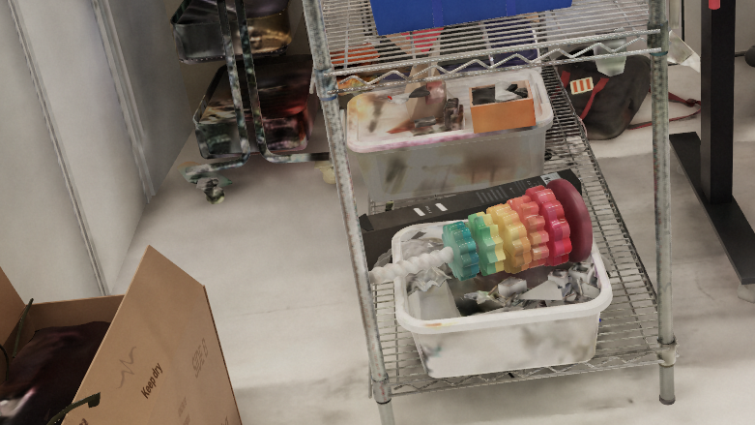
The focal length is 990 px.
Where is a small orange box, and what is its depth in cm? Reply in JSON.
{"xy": [484, 119], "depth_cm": 211.7}
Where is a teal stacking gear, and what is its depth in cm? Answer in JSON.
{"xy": [463, 249], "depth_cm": 167.5}
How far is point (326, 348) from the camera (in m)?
2.031
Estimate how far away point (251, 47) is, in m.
2.508
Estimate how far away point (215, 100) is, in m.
2.767
